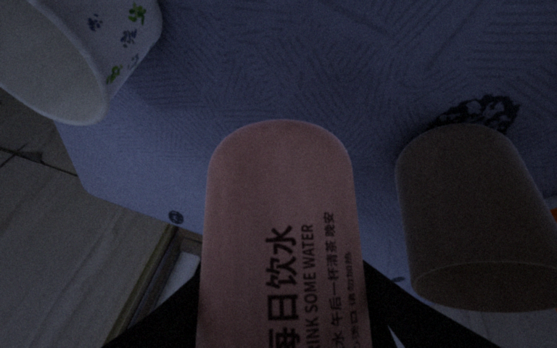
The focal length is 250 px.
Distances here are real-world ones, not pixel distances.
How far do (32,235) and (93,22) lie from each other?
2.001 ft

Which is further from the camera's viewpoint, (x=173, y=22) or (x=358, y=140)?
(x=358, y=140)

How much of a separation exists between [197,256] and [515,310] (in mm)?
708

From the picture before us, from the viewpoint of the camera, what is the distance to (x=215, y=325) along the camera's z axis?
0.237ft

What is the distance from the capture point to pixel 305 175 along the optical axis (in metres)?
0.079

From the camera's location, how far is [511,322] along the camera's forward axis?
1.051 meters

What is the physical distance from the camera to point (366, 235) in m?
0.320

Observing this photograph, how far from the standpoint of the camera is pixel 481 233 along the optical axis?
12.3 centimetres

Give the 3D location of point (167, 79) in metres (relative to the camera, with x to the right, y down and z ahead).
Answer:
(-0.090, -0.077, 0.206)

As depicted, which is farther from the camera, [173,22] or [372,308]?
[173,22]

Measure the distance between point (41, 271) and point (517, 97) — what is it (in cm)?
73.5

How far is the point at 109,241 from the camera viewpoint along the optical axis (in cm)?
56.0

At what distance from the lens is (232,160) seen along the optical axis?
84 millimetres

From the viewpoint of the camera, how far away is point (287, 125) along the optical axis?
0.281 feet

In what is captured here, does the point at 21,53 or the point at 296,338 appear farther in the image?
the point at 21,53

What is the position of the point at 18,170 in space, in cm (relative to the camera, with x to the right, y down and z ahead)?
(-59.2, -0.9, 57.8)

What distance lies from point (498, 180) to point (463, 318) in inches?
60.85
